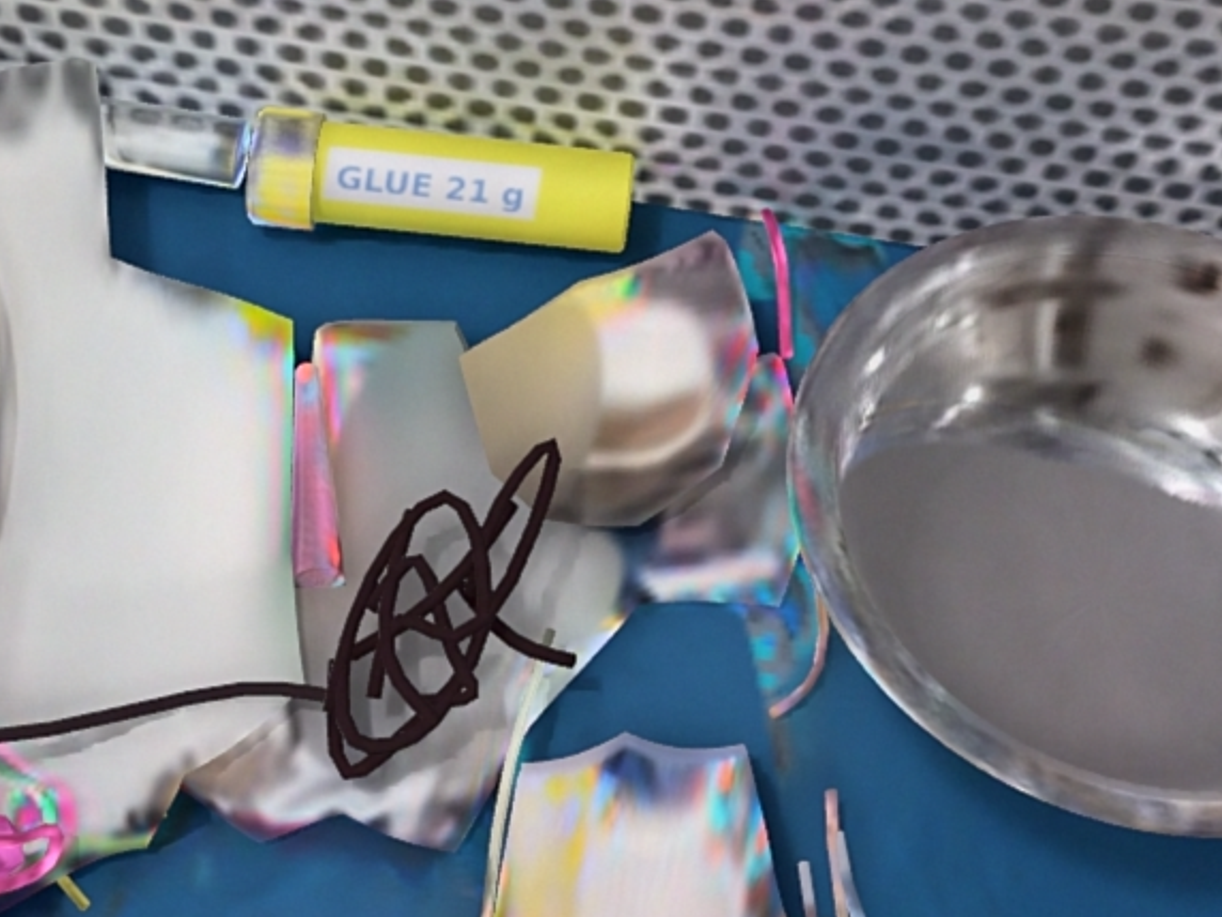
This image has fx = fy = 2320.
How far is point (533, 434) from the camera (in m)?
0.558
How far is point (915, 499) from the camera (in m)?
0.582
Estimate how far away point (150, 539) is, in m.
0.520
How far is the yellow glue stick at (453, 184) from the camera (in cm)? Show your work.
True size ≈ 8.1 cm
Edge pixels: (314, 170), (630, 203)
Size in the image = √((630 - 314)² + (203 - 170)²) = 318 px
Distance from the camera = focal length × true size / size in the image = 2320 × 8.1 / 318 = 59.1 cm
